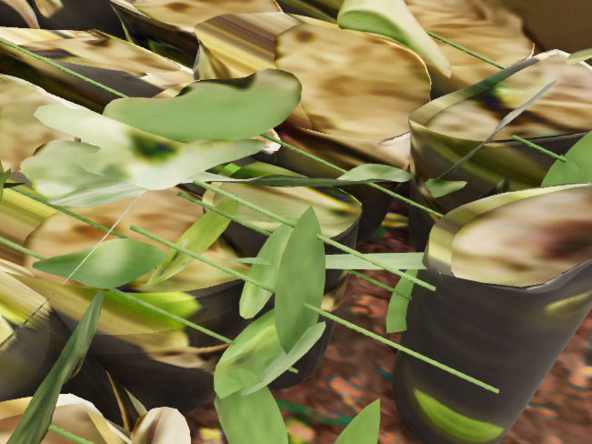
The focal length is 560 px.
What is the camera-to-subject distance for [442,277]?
0.274 metres

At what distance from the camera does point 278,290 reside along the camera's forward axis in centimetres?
23.8

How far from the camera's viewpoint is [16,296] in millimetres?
285

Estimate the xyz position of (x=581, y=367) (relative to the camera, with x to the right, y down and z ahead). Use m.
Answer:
(0.238, 0.121, 0.480)

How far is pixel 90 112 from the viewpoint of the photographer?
218 mm

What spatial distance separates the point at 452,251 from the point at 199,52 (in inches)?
10.92

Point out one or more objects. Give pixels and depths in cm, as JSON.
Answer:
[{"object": "plant", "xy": [97, 170], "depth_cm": 22.9}]

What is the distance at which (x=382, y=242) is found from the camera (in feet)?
1.827

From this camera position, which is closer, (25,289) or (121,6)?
(25,289)

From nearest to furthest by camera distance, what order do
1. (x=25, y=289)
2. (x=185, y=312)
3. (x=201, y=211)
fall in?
1. (x=25, y=289)
2. (x=185, y=312)
3. (x=201, y=211)

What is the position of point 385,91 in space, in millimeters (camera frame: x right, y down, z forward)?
(74, -109, 471)

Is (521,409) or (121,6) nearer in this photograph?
(521,409)

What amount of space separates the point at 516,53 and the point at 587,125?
0.430 feet

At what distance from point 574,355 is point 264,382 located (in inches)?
13.88

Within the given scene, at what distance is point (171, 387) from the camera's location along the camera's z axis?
36.9cm

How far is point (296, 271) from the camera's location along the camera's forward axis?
0.250 m

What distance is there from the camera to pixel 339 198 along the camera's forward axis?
35.1 cm

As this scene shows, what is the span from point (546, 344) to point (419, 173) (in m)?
0.161
